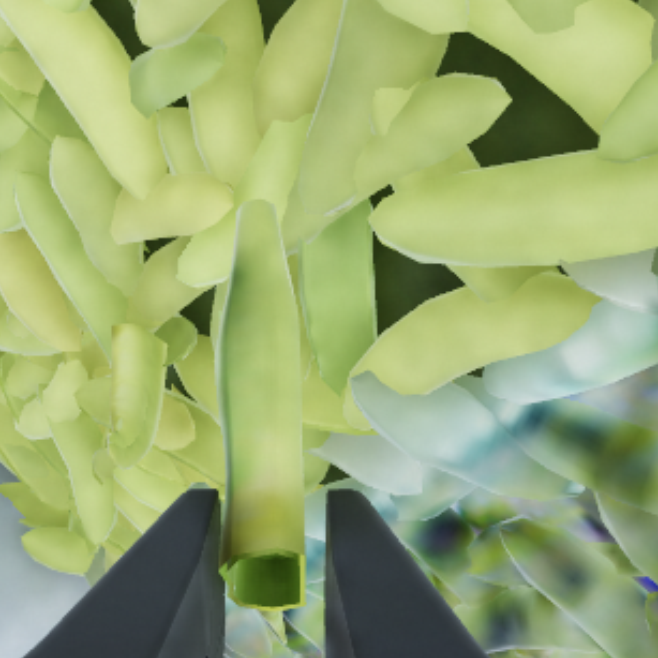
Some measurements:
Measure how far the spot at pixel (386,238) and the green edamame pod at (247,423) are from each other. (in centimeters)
5.7
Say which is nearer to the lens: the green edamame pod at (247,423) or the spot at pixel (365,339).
green edamame pod at (247,423)
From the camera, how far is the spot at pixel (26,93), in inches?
6.6
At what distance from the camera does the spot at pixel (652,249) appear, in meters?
0.119
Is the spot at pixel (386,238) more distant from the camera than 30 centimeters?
No
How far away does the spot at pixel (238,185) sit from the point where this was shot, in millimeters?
147
